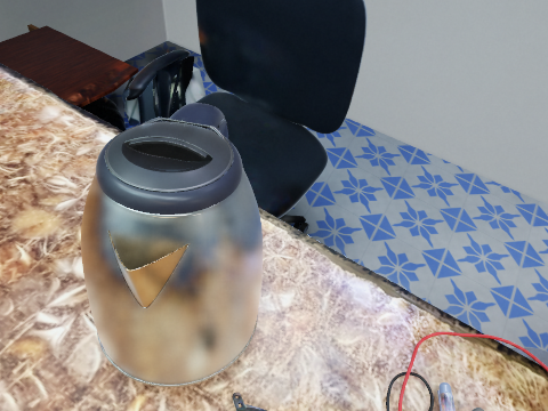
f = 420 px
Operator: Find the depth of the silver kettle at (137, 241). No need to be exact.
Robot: 27 cm
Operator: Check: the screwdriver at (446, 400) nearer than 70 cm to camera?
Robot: yep
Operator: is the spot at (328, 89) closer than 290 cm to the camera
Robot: yep
